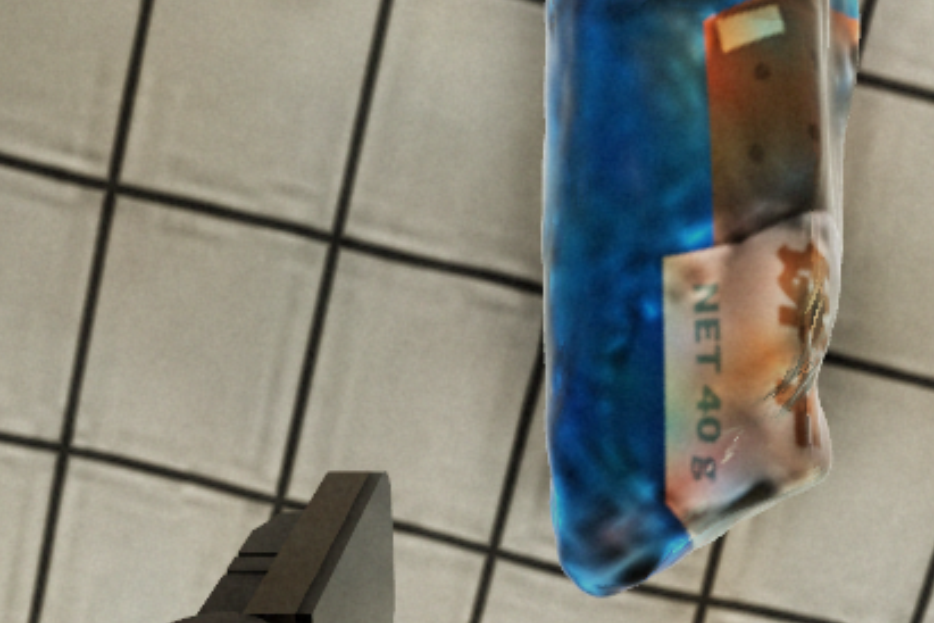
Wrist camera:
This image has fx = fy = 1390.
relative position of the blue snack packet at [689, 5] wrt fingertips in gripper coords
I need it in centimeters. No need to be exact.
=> left: 0 centimeters, up: 6 centimeters and forward: 3 centimeters
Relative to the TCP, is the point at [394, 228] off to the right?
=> no
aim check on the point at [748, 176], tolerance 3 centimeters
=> no
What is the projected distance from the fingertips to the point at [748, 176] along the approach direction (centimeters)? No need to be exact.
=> approximately 2 centimeters
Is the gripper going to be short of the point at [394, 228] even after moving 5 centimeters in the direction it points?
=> yes
